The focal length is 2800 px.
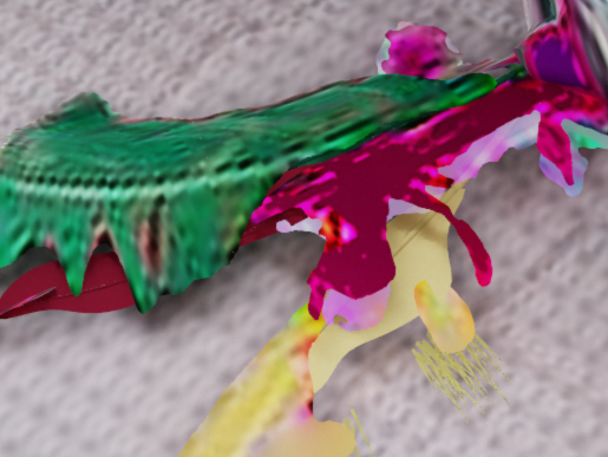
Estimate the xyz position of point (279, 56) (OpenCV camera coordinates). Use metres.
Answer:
(-0.006, -0.045, 0.733)

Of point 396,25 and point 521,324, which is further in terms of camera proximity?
point 396,25

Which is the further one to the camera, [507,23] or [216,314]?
[507,23]

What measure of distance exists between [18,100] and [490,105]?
12.4 centimetres

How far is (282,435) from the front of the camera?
0.652 metres

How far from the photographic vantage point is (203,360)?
0.678m

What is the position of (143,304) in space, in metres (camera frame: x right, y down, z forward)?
(-0.039, 0.018, 0.672)

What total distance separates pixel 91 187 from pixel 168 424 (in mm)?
63

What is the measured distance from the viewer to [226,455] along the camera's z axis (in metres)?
0.650

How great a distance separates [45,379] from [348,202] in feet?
0.278

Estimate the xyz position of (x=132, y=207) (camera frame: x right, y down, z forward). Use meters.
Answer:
(-0.042, -0.005, 0.682)

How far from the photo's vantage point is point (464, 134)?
69.0cm

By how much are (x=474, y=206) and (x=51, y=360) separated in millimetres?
114

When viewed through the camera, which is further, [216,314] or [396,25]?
[396,25]

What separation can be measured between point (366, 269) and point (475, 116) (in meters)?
0.054

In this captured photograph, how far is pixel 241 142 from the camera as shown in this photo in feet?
2.271

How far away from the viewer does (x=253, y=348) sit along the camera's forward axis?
0.680 m

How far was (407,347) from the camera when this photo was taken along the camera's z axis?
0.680m

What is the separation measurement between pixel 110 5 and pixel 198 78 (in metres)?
0.035

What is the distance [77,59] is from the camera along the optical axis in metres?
0.732

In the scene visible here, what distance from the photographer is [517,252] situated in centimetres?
69.7
